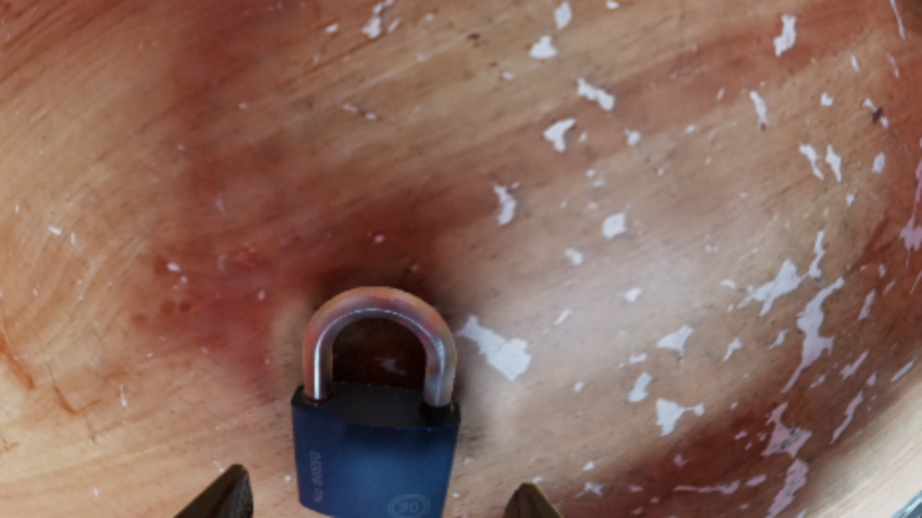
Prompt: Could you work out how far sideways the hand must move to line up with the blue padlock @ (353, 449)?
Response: Left by 6 mm

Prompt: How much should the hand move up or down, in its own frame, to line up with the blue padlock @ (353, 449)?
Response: Up by 11 mm

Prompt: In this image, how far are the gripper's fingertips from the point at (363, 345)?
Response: 36 mm

